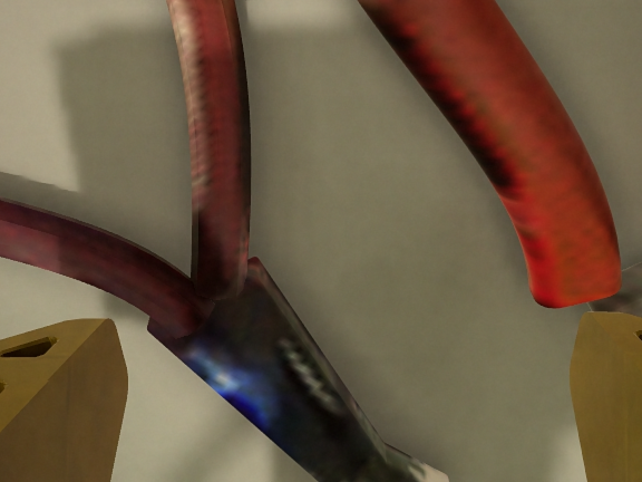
(1) How far from the red handled pliers seen at (246, 358) is point (239, 203)?
Solution: 3.9 cm.
(2) Find the depth of the red handled pliers seen at (246, 358).
Solution: 17.7 cm.
(3) Who's farther from the camera here, point (266, 296) or point (428, 45)?
Solution: Point (266, 296).
(4) How far off is point (65, 243) from point (59, 364)?
Solution: 6.2 cm.
